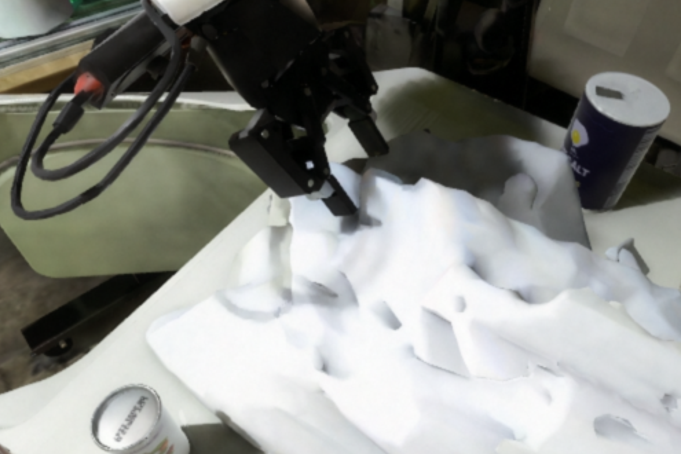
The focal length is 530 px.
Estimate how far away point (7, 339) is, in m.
1.355
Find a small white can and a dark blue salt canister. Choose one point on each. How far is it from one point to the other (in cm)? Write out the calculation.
Small white can: pixel (153, 431), depth ≈ 33.1 cm
Dark blue salt canister: pixel (611, 161), depth ≈ 54.5 cm
Offset in the image plane ≈ 40.9 cm
Depth offset = 54.5 − 33.1 = 21.4 cm
Straight-line distance = √(offset in the image plane² + depth offset²) = √(40.9² + 21.4²) = 46.2 cm
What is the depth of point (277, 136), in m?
0.338
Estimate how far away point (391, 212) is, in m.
0.402
